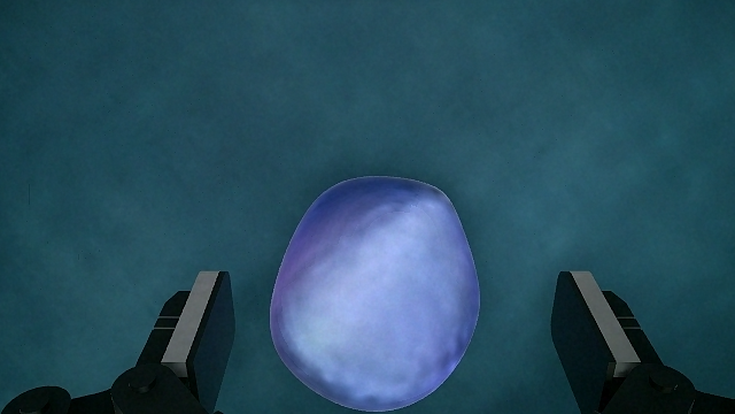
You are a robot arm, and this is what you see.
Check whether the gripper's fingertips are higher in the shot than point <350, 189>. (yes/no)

No.

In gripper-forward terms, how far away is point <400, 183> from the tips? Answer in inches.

Along the gripper's pointing direction, point <400, 183> lies ahead of the fingertips by 0.4 in.

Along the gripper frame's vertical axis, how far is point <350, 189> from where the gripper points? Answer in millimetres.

For the arm to point straight at point <350, 189>, its up/down shift in gripper coordinates is 26 mm up.

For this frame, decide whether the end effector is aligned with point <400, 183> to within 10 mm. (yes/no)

No.

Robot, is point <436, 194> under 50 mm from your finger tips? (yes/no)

Yes.

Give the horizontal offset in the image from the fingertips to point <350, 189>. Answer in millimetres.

For the fingers to line up with point <350, 189>, the hand should shift 11 mm left.

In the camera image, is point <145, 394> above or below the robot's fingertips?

Point <145, 394> appears below the robot's fingertips in the camera image.

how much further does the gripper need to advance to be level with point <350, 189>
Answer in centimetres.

The fingertips would come level with point <350, 189> after a forward move of 0.7 cm.

